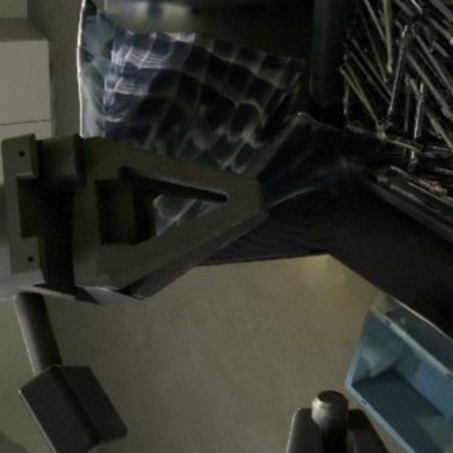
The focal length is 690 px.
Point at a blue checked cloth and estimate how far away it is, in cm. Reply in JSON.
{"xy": [204, 99], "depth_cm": 57.5}
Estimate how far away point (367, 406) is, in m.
1.883
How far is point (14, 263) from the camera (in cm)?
28.4
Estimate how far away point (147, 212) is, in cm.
34.3
